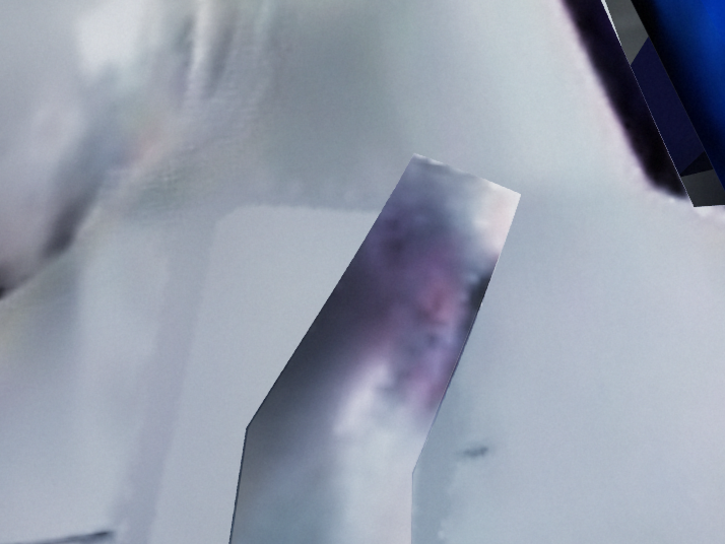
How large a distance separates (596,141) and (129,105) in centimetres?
18.4

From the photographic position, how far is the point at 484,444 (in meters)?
0.19

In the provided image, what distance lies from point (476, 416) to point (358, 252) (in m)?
0.10

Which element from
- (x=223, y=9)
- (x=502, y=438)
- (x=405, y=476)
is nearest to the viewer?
(x=405, y=476)

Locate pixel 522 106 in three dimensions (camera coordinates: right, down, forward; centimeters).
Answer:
(6.2, -6.5, 22.9)

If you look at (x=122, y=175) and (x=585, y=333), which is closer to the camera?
(x=585, y=333)

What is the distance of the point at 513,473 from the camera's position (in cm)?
18.9

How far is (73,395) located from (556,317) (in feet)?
0.56

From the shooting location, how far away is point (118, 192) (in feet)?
0.74

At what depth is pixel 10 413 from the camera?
0.20m

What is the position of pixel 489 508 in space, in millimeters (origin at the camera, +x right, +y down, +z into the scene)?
(40, 75, 187)

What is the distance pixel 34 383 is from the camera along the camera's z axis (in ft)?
0.67

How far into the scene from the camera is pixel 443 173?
127mm

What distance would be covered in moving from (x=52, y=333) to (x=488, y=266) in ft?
0.55

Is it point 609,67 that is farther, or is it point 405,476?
point 609,67

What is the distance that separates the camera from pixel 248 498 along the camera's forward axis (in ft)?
0.31

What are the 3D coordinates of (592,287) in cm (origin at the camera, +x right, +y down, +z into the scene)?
(8.1, 0.6, 20.6)

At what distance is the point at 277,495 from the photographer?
93mm

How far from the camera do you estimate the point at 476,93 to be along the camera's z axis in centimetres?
23.1

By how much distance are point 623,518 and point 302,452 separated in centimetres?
13.6

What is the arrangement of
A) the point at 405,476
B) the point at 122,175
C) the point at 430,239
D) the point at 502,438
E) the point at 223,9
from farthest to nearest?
the point at 223,9 → the point at 122,175 → the point at 502,438 → the point at 430,239 → the point at 405,476

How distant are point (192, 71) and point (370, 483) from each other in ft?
0.65
